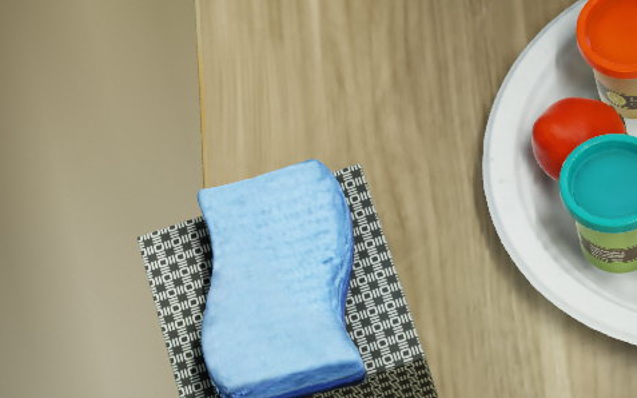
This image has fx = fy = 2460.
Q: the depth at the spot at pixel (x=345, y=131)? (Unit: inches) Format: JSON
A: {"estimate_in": 48.8}
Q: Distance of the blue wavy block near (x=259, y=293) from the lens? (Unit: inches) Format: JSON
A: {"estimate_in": 43.6}
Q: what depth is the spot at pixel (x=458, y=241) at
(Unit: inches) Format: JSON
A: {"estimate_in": 47.1}
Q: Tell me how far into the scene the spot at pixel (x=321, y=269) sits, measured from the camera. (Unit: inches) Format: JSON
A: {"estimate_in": 43.7}
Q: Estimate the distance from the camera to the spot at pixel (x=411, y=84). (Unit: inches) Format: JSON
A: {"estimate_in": 49.1}
